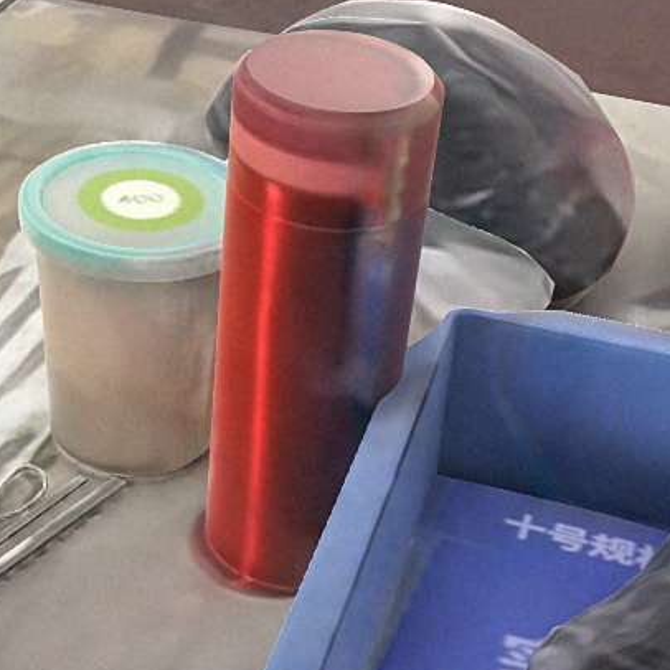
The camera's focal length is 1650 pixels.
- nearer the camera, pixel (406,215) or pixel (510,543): pixel (406,215)
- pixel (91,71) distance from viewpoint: 88.5 cm
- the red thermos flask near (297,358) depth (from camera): 52.0 cm
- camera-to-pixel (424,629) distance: 54.7 cm
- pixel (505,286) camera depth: 66.4 cm
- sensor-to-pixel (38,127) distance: 83.0 cm
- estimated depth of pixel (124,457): 60.9 cm
